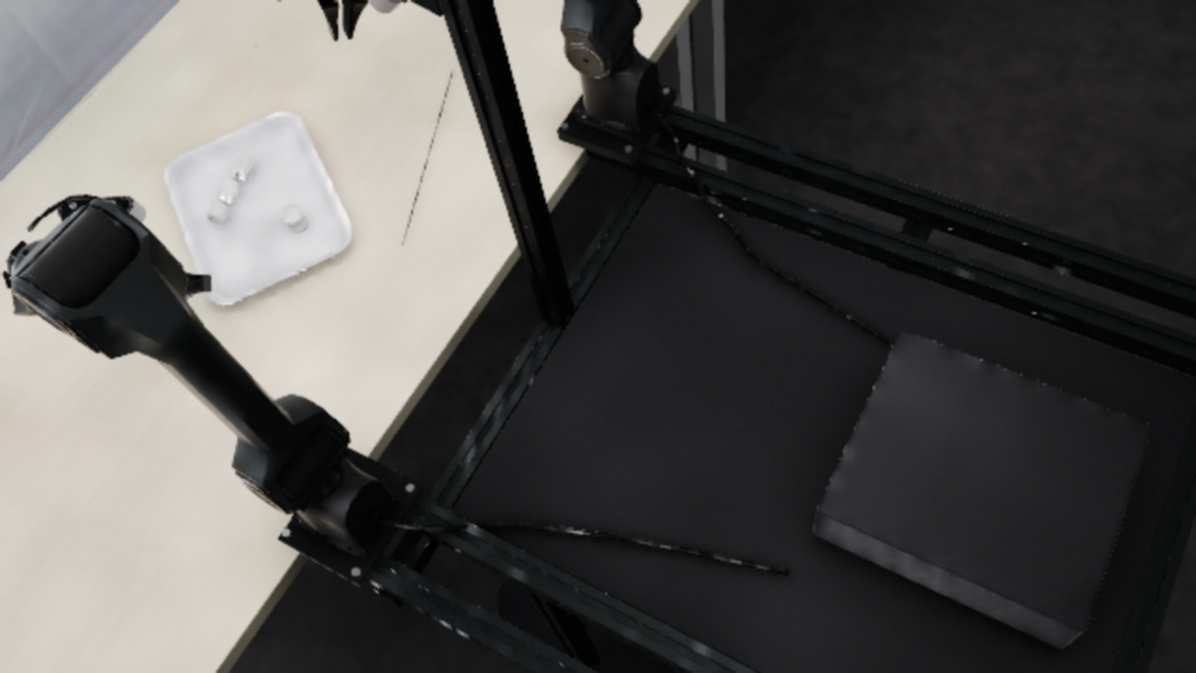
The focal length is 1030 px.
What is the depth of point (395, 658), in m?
1.80
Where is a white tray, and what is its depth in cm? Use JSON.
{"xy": [266, 243], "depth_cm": 133.6}
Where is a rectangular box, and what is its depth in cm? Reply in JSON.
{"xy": [1002, 537], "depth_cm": 98.4}
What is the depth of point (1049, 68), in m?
2.27
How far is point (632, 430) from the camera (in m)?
1.16
